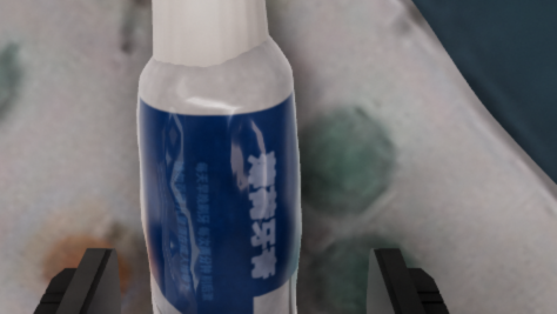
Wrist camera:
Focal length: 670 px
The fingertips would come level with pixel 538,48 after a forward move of 20 mm.
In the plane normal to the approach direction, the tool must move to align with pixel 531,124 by 77 mm right and 36 mm up.
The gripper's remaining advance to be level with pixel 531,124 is 20 mm.
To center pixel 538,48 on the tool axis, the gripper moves 76 mm right and 56 mm up.
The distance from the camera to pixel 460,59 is 174 mm.
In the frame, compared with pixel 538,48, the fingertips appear lower.
